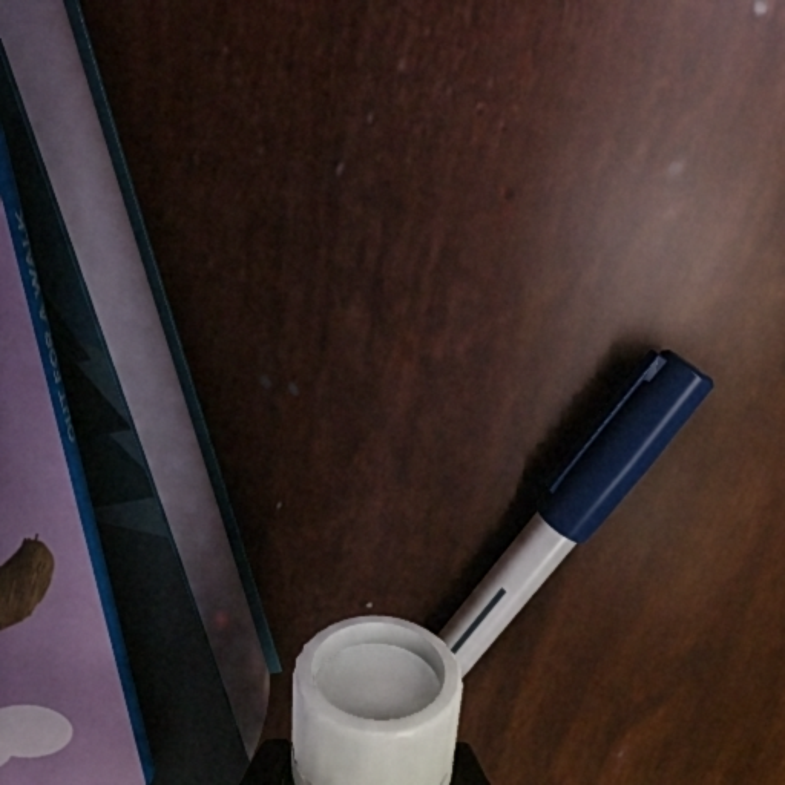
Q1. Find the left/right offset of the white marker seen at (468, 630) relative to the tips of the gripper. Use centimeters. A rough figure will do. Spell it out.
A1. right: two centimetres

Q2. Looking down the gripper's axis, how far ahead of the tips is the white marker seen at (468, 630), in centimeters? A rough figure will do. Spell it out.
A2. five centimetres

